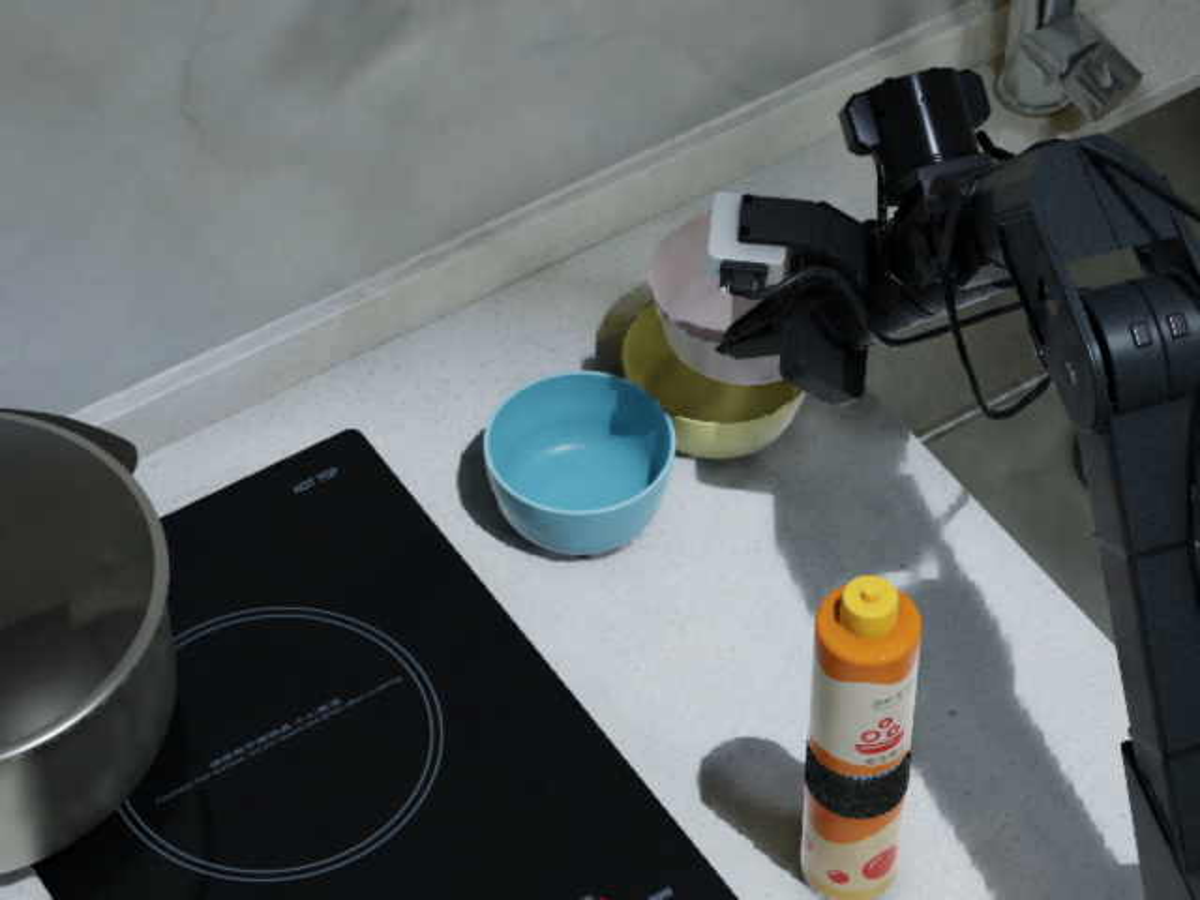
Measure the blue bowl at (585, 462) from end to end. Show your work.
Physical span ≈ 11.2 cm
Edge pixels: (486, 463), (673, 463)
Apparent span = 673 − 486 = 187 px
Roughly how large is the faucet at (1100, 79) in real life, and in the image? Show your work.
Physical span ≈ 4.3 cm
Edge pixels: (1076, 104), (1124, 56)
Apparent span = √((1124 − 1076)² + (104 − 56)²) = 68 px
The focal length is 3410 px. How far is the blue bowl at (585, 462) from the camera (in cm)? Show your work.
Depth = focal length × physical span ÷ apparent span = 3410 × 11.2 ÷ 187 = 204.2 cm
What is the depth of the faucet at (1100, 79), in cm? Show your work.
Depth = focal length × physical span ÷ apparent span = 3410 × 4.3 ÷ 68 = 215.6 cm
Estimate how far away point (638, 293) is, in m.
2.142
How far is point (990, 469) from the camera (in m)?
2.316
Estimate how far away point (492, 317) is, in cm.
213.0
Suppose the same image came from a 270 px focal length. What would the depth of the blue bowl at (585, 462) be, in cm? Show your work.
Depth = focal length × physical span ÷ apparent span = 270 × 11.2 ÷ 187 = 16.2 cm
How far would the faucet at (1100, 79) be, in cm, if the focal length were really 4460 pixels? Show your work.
Depth = focal length × physical span ÷ apparent span = 4460 × 4.3 ÷ 68 = 282.0 cm
